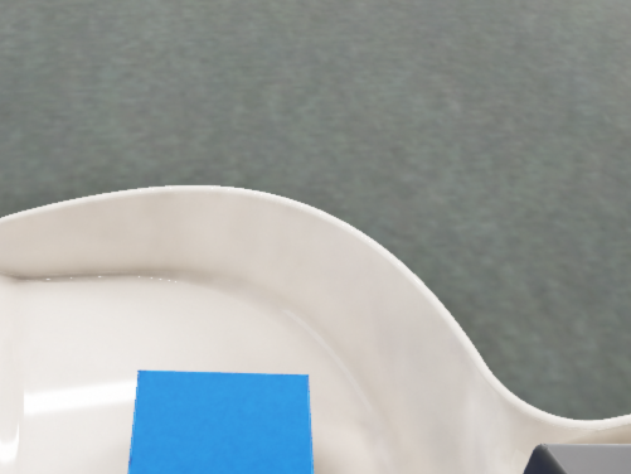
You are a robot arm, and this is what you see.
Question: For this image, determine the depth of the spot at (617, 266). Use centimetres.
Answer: It's about 27 centimetres away.

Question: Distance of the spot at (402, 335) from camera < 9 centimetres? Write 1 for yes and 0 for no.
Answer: 0

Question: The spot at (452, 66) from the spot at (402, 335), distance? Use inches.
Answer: Around 7 inches.

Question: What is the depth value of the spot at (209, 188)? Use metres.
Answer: Its depth is about 0.19 metres.

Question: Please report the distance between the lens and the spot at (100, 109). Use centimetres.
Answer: Approximately 26 centimetres.

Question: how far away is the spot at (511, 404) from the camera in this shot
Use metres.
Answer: That's 0.15 metres.

